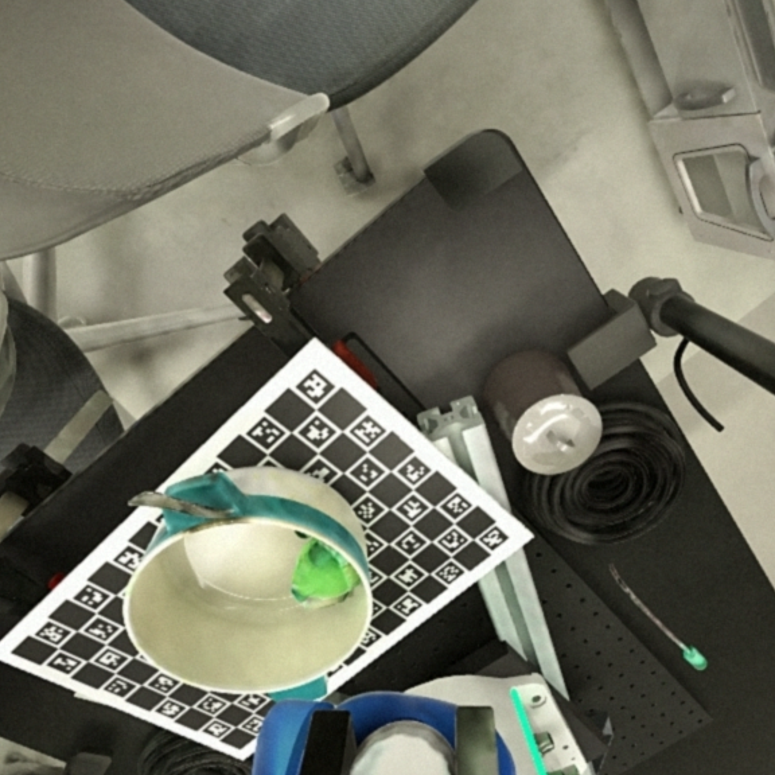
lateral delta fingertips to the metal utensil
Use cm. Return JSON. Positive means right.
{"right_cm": -11.3}
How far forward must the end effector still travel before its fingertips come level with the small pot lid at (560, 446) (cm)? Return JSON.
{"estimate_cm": 19.9}
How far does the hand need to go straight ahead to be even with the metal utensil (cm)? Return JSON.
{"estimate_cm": 11.6}
